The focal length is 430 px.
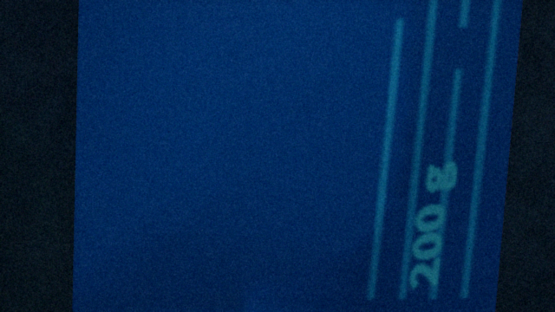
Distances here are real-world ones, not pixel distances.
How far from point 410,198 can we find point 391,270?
16 mm

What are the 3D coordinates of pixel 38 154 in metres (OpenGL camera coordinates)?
(-0.078, 0.000, -0.140)

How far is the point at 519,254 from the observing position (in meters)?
0.141

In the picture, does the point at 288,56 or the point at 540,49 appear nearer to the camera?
the point at 288,56

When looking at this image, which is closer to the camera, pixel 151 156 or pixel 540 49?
pixel 151 156

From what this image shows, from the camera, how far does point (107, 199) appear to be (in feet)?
0.298

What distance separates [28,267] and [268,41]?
0.115 meters

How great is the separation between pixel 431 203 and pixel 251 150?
39mm

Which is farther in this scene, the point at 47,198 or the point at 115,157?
the point at 47,198

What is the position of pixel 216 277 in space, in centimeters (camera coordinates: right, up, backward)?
(-1.3, -2.6, -9.2)

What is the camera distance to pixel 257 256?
0.091m

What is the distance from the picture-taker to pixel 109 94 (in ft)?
0.293

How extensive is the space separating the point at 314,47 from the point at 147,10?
1.37 inches

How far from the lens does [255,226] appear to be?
91 mm

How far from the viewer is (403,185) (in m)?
0.090

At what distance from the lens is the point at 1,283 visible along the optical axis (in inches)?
5.64

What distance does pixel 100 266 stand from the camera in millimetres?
92

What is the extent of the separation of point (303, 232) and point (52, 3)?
110 millimetres

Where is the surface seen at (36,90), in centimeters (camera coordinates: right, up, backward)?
(-7.7, 2.1, -13.8)

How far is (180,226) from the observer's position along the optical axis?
9.1 centimetres
